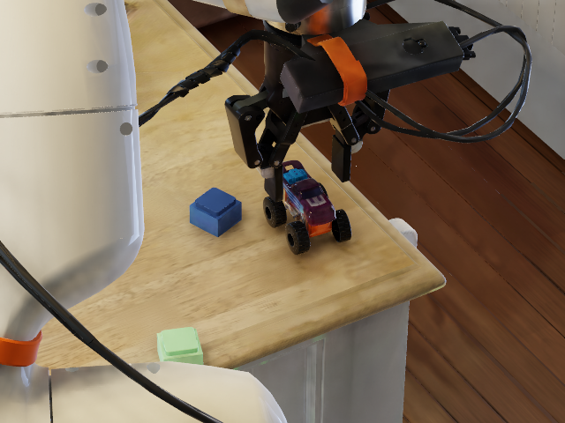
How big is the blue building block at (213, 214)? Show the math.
Real size ≈ 3.8 cm
Edges: (206, 231), (225, 192)
Size in pixels = √((225 - 206)² + (231 - 192)²) = 43 px
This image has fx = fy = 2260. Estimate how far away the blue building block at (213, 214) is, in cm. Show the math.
Distance from the camera = focal length · real size / size in pixels = 2260 · 3.8 / 43 = 199.7 cm
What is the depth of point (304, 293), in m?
1.86
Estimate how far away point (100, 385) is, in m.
1.19
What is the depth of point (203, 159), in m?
2.00
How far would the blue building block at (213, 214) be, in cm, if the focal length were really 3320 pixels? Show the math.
Distance from the camera = focal length · real size / size in pixels = 3320 · 3.8 / 43 = 293.4 cm
